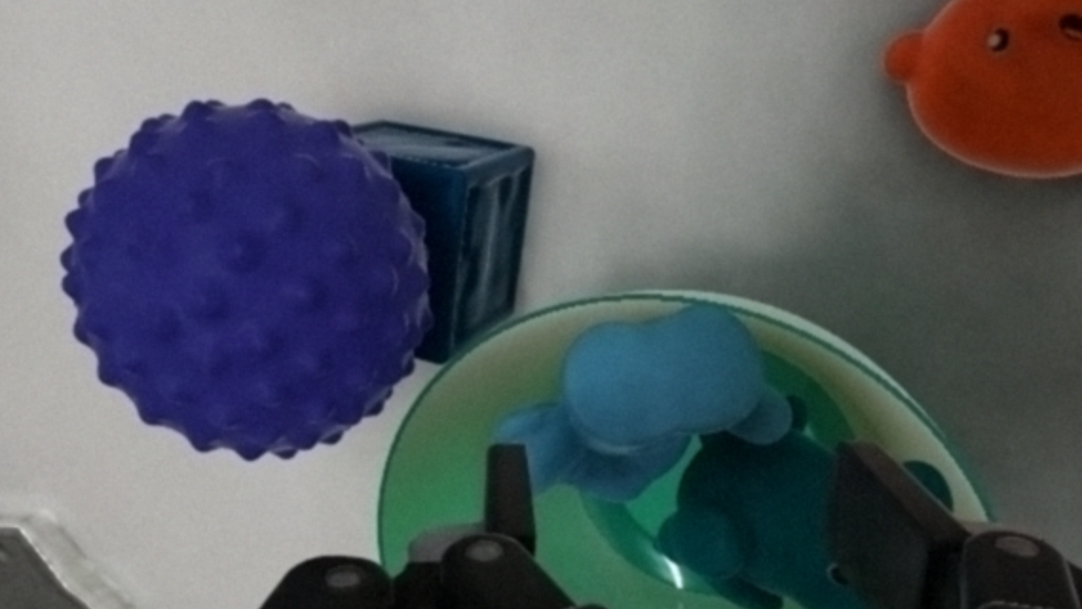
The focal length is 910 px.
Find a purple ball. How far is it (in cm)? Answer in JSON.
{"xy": [221, 306], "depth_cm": 18.1}
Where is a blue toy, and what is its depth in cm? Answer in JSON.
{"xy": [600, 424], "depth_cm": 20.1}
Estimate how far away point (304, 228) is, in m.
0.185
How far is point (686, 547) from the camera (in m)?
0.249
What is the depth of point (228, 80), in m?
0.310
